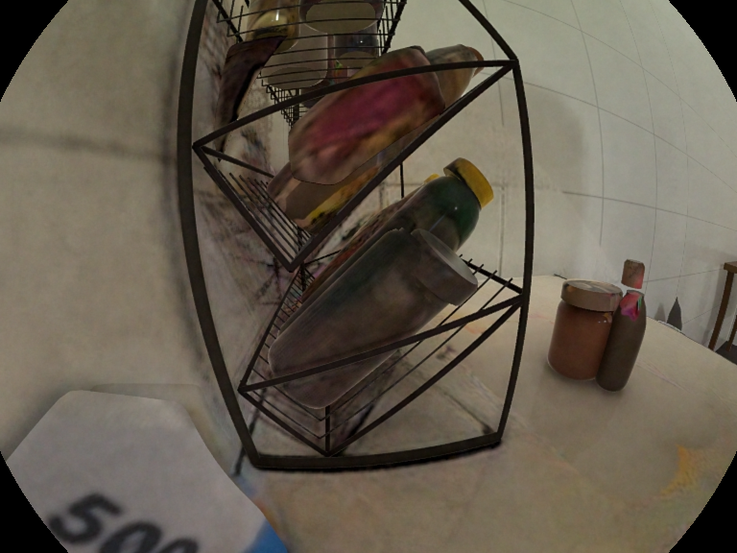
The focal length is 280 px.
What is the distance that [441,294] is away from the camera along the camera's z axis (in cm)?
16.2

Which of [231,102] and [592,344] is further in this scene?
[592,344]

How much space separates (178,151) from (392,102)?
0.396 feet

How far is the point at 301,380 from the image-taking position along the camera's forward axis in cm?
17.8

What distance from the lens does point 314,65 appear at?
19.8cm

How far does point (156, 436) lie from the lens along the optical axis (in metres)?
0.060

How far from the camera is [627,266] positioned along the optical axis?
0.172 metres

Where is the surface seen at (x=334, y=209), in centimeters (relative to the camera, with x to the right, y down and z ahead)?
(-3.1, -6.0, 24.7)

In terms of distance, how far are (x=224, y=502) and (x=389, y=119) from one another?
210 millimetres

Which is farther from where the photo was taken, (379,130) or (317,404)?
(317,404)

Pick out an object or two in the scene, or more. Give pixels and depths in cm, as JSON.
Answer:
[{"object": "black wire spice rack", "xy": [252, 51], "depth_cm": 13.7}, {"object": "small brown bottle", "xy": [625, 341], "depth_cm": 16.9}]

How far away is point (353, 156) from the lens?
15.5 cm

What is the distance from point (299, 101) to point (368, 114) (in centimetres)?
5.0

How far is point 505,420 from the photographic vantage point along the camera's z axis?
0.162 meters

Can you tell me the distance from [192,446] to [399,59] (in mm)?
224

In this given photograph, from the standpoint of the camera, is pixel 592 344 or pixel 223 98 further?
pixel 592 344

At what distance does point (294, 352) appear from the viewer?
7.15 inches

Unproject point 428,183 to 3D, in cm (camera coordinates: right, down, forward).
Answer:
(5.6, -8.7, 25.0)
